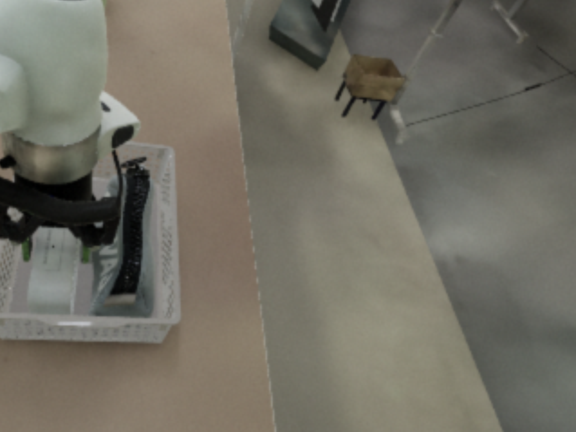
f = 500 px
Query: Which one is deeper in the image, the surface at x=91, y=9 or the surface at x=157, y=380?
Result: the surface at x=157, y=380
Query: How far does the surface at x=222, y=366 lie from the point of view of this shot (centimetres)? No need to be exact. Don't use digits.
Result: sixty-two centimetres
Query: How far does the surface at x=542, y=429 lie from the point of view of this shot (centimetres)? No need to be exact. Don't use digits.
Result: one hundred eighty-five centimetres
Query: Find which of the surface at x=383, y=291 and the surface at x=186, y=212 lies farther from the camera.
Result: the surface at x=383, y=291
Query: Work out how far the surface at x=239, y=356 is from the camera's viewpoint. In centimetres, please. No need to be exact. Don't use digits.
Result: sixty-three centimetres
